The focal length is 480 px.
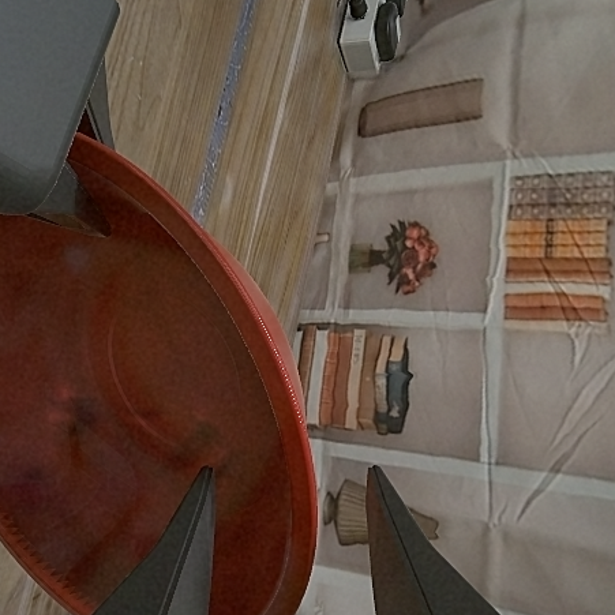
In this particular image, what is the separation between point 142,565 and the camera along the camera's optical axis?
0.081 metres

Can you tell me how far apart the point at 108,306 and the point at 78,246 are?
0.080 feet

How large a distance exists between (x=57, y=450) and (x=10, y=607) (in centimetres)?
17.8

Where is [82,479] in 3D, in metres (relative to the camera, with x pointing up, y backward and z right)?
(-0.072, -0.190, -0.094)

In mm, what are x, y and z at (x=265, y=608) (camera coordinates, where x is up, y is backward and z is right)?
(-77, -116, -11)

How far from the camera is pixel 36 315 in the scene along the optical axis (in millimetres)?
184

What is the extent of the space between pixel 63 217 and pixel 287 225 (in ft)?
1.575

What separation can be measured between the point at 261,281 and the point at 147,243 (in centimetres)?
39.0

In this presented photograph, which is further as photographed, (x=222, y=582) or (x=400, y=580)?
(x=222, y=582)

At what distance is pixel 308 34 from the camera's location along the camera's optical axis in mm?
601

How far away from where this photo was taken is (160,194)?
0.312 ft

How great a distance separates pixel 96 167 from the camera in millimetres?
101

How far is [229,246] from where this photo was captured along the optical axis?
1.579 feet

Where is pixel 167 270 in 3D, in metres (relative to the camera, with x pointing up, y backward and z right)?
(0.012, -0.162, -0.048)

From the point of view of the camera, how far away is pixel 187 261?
0.156 metres

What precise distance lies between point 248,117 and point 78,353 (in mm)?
365

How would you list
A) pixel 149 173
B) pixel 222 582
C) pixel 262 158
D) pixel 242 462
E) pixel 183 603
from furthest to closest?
pixel 262 158, pixel 149 173, pixel 242 462, pixel 222 582, pixel 183 603

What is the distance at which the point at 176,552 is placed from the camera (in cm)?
8.4

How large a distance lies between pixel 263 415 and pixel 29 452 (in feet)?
0.344

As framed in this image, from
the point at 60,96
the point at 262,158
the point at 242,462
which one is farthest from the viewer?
the point at 262,158

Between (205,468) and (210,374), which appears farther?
(210,374)

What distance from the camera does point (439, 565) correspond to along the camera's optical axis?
0.084 metres
